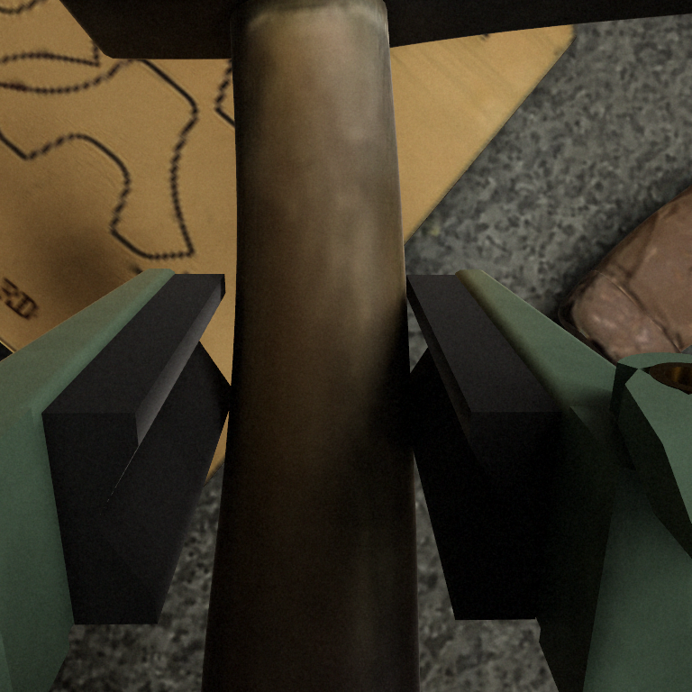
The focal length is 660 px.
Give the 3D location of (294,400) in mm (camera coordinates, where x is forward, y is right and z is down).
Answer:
(89, -7, 7)

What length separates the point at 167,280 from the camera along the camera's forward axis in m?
0.096

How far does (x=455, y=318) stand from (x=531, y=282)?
0.127m

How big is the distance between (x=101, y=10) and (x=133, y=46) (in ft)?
0.036

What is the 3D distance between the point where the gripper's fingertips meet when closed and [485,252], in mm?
109

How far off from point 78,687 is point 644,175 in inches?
8.82

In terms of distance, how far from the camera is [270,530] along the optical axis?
3.49 inches

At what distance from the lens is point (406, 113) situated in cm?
17.9

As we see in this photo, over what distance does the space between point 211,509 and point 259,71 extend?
13.5cm

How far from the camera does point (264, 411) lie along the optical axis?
8.9cm

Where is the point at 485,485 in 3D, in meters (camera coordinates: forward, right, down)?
(0.066, 0.014, 0.014)

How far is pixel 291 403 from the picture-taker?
8.9 cm

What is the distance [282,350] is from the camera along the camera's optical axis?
0.292 feet

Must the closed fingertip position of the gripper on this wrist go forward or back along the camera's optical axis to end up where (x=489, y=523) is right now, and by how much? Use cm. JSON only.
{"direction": "back", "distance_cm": 4.2}

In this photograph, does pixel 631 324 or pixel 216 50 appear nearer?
pixel 216 50

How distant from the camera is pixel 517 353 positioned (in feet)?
0.224

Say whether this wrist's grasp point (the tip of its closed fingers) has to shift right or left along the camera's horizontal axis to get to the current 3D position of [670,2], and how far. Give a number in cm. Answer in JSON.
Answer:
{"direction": "right", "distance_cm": 5.6}

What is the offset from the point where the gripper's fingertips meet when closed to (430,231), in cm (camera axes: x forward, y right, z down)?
(9.4, 3.0, -3.4)

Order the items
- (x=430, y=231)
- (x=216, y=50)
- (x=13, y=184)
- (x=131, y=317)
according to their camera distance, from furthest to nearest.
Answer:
(x=430, y=231) → (x=13, y=184) → (x=216, y=50) → (x=131, y=317)

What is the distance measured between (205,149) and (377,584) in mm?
129

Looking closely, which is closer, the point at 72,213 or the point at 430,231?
the point at 72,213

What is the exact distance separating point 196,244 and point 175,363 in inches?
4.48

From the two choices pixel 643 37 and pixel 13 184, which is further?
pixel 643 37

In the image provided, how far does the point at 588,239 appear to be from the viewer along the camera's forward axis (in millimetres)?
199

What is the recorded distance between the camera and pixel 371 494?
8.8 cm

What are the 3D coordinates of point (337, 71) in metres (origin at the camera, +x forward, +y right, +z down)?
(0.090, -0.001, -0.037)

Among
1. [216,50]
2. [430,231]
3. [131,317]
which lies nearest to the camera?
[131,317]
